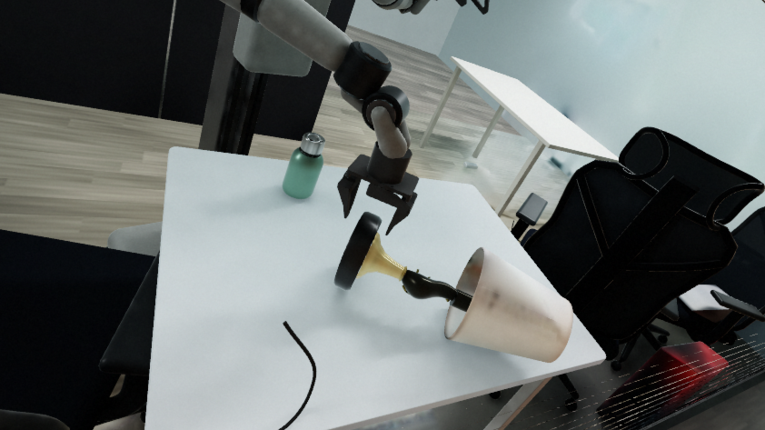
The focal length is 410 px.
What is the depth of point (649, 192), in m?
1.127
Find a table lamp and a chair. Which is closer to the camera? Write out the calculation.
Table lamp: pixel (481, 298), depth: about 62.3 cm
Chair: pixel (667, 218), depth: about 111.5 cm
Compare the depths: 62.3 < 111.5
Closer to the camera: table lamp
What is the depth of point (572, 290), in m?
1.340
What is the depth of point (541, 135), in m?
2.200
